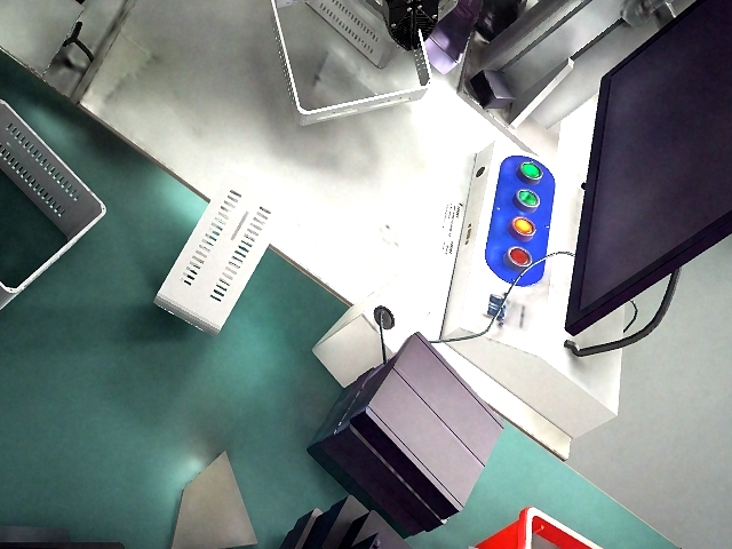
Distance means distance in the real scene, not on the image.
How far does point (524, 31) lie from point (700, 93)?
0.345 meters

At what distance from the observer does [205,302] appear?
1049mm

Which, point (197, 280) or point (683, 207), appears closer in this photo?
point (197, 280)

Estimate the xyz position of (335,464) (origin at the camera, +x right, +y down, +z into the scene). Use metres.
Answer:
(-0.027, 0.171, 1.206)

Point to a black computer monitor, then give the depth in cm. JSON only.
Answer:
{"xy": [677, 185], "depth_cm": 130.6}

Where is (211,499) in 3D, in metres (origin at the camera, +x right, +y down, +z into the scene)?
(-0.128, 0.186, 1.109)

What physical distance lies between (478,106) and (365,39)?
180mm

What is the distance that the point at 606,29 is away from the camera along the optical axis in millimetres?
1643

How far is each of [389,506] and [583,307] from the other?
0.938ft

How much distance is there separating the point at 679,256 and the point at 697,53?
1.064 ft

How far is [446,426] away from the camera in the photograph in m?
1.209

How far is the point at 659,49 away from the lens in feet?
5.043

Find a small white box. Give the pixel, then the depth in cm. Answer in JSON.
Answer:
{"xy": [355, 327], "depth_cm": 124.1}

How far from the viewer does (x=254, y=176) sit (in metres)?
1.060

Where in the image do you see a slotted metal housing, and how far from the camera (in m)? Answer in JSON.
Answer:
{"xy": [366, 106], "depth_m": 1.364}

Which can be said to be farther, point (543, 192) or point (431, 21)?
point (543, 192)

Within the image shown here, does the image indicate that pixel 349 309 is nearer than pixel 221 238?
No

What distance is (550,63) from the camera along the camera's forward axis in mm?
1685

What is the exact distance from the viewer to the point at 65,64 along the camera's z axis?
4.500 ft

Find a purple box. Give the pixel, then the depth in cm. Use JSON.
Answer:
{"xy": [414, 403], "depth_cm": 119.5}

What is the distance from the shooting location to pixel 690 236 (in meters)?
1.229
